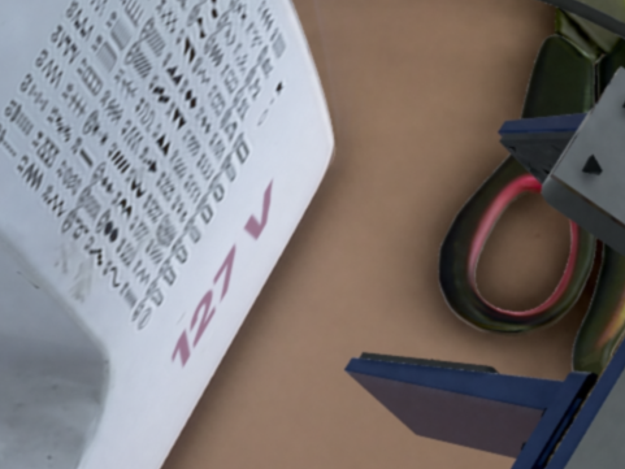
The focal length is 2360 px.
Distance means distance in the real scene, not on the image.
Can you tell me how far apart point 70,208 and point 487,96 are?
0.209 metres

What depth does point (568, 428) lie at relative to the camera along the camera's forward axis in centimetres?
46.5

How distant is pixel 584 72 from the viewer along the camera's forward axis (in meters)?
0.700

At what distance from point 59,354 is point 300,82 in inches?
3.95

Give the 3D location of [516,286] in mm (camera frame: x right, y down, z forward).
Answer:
(60, 15, 691)

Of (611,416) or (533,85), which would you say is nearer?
(611,416)

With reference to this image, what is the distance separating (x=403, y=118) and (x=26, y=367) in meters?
0.166

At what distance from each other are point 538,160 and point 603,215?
10.7 centimetres

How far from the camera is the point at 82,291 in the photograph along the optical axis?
0.557 metres

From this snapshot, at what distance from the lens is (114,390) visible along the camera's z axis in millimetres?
602

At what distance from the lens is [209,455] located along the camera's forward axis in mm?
682

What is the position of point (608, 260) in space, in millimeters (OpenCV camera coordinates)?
(85, 7, 681)

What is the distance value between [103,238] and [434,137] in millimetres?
177

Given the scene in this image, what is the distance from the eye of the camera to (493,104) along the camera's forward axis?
0.709 meters

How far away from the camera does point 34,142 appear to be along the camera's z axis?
0.508m

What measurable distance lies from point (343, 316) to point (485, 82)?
8.4 centimetres

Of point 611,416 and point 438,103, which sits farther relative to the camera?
point 438,103

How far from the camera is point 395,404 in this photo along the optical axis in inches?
21.60

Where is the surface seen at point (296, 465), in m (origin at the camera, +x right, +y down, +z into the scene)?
(-0.004, 0.066, 0.679)

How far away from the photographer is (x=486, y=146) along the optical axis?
0.705 meters
